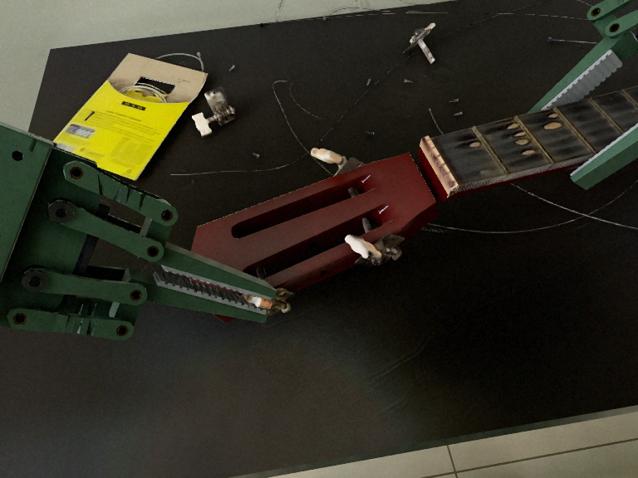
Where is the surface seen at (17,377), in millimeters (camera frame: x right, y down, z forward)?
(-220, 101, 337)

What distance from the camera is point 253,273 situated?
13.03 inches

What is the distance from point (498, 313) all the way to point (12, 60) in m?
0.62

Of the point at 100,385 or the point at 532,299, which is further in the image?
the point at 532,299

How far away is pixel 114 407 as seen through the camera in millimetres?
322

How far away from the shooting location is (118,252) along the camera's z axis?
39.4 cm

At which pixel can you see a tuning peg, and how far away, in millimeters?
(340, 162), 327 millimeters

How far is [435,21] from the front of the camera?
0.57 metres

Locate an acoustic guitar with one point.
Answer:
(476, 158)

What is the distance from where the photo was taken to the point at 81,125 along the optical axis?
467 millimetres

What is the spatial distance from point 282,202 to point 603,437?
1000mm

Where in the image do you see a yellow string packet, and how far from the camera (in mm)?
(130, 141), 453 mm

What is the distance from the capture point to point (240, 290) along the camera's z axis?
27.1 cm

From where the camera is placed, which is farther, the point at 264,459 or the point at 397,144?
the point at 397,144

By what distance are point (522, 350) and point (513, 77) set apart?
1.034 ft

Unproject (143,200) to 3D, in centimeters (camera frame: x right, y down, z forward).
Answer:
(-8.9, -2.0, 23.5)

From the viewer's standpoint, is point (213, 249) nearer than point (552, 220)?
Yes

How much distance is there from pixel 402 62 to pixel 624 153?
0.29 meters

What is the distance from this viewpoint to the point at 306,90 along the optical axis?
505 millimetres

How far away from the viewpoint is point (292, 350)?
341mm
